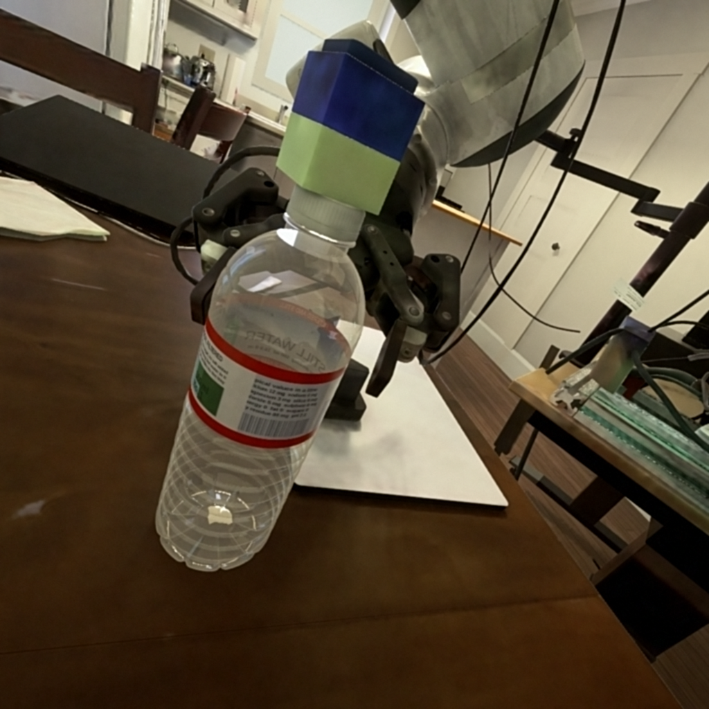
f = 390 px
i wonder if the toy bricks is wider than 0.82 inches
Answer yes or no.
Yes

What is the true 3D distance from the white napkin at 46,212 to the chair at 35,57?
18.1 inches

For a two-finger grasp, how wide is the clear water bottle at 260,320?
2.3 inches

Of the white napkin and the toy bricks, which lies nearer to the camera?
The toy bricks

